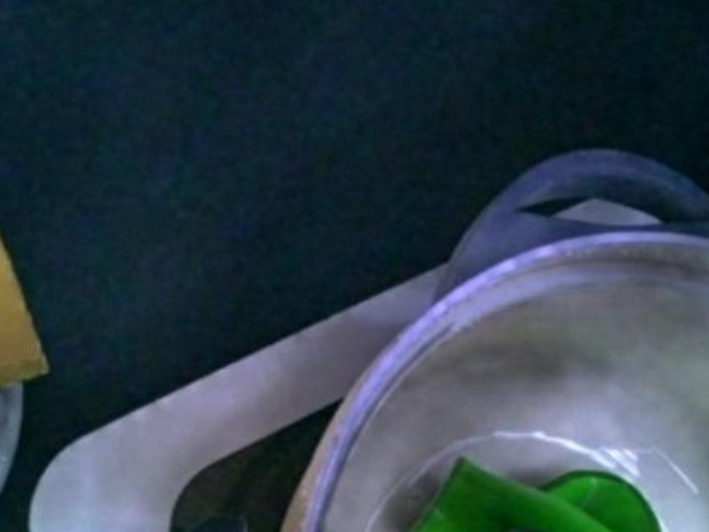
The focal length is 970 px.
1. Determine whether the spot at pixel 616,433 or the spot at pixel 443,331 is closer to the camera.
spot at pixel 443,331
2. What's the depth to the spot at pixel 513,446? [inches] Number only.
7.6
3. camera to the spot at pixel 572,252 distance pls
[inches] Number only.
5.7
4. how far away is the spot at pixel 572,252 from the spot at pixel 443,331
[inches] Number only.
0.9
5. Could you estimate how far the spot at pixel 157,123 is from the camera? [inches] Number only.
9.3
